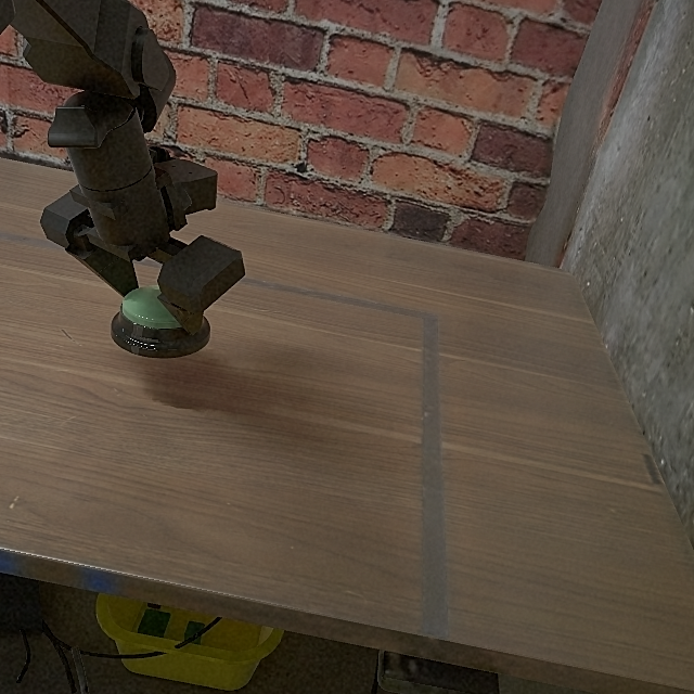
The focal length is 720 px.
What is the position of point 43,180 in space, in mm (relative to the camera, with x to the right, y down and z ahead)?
(-455, -250, 1087)

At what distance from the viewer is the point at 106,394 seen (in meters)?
0.67

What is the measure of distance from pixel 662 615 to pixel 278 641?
0.90 m

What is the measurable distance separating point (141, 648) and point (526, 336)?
35.53 inches

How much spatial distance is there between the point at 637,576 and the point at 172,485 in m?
0.38

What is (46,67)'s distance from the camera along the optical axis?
45.7cm

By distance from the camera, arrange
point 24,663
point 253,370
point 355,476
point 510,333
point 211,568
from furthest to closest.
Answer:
point 24,663, point 510,333, point 253,370, point 355,476, point 211,568

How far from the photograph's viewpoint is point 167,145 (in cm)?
110.3

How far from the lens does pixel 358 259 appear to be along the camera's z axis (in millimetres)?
1031

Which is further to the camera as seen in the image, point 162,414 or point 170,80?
point 162,414

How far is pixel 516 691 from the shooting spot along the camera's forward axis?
1004 millimetres

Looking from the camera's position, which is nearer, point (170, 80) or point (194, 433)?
point (170, 80)

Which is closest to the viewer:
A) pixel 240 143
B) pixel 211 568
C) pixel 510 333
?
pixel 211 568

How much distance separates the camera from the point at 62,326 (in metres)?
0.75

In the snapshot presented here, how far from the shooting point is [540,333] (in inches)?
36.50

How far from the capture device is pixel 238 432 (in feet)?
2.14

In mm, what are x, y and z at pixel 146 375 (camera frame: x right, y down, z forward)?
(-194, 28, 703)

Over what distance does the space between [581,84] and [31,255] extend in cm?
104.5

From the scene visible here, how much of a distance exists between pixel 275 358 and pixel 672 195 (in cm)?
48.9

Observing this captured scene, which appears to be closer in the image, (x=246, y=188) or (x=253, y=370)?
(x=253, y=370)

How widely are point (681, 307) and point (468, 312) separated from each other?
271 millimetres

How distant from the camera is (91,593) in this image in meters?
1.50

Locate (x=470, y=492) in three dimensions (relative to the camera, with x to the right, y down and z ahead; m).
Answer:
(0.108, 0.128, 0.635)
